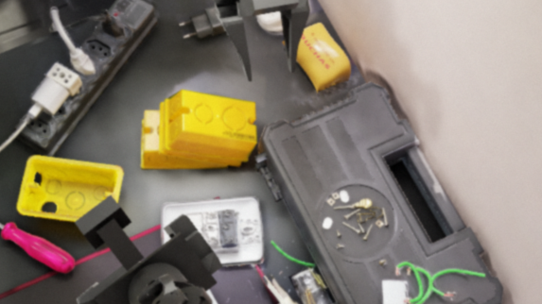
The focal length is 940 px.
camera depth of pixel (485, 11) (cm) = 87.6
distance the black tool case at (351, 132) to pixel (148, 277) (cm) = 36.6
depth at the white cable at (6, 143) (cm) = 113.2
